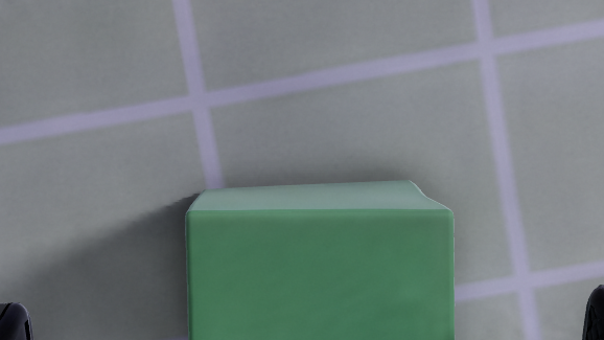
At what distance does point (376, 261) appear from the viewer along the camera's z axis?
118 mm

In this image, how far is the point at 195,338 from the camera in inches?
4.66

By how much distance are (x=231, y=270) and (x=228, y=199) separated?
0.051 ft

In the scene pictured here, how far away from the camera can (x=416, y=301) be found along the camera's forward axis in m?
0.12

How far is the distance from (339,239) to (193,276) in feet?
0.06

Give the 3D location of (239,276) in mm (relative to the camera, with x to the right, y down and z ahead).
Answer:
(-8, 14, 118)

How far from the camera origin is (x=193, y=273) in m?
0.12

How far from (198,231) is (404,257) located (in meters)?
0.03

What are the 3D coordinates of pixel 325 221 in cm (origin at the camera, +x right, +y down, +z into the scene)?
(0.3, 0.6, 11.8)

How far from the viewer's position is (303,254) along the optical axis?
0.12 m

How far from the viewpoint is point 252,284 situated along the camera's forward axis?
118 millimetres

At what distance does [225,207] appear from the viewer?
12.1cm

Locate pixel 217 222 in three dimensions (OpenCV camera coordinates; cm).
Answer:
(-1.1, 0.7, 11.8)

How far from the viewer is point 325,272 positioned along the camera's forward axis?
0.12 m

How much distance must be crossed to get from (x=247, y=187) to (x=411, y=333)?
42 millimetres

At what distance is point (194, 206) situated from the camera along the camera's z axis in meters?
0.12

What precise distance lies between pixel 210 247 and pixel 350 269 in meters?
0.02
